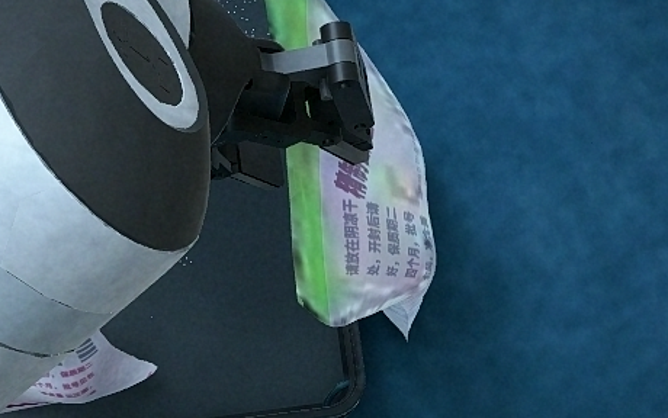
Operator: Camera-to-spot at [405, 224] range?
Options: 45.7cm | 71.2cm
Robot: 71.2cm
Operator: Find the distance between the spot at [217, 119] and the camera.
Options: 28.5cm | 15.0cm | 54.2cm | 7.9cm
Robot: 54.2cm
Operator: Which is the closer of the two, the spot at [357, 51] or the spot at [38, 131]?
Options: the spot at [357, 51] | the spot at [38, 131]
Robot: the spot at [38, 131]
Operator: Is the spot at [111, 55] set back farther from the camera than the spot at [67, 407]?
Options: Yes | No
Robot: No
